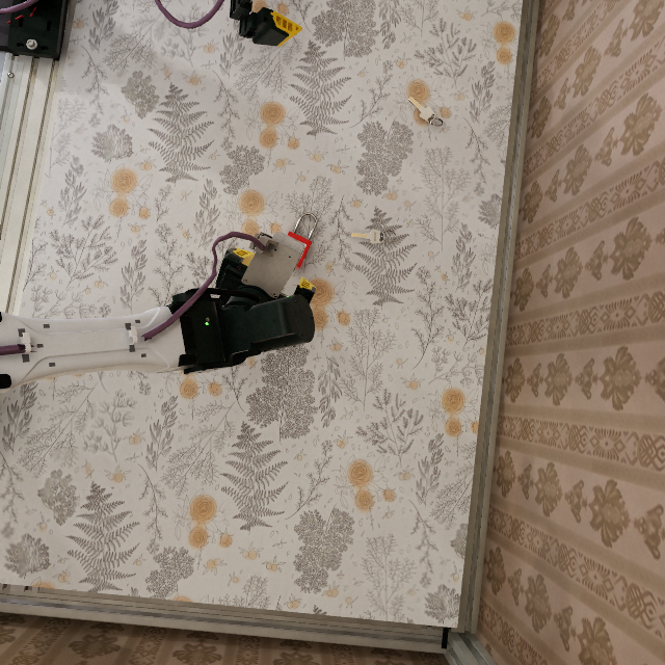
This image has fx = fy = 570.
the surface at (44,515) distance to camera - 0.82 m
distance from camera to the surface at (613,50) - 0.72 m
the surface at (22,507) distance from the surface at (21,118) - 0.58 m
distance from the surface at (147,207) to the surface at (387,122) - 0.40 m
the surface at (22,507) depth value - 0.82 m
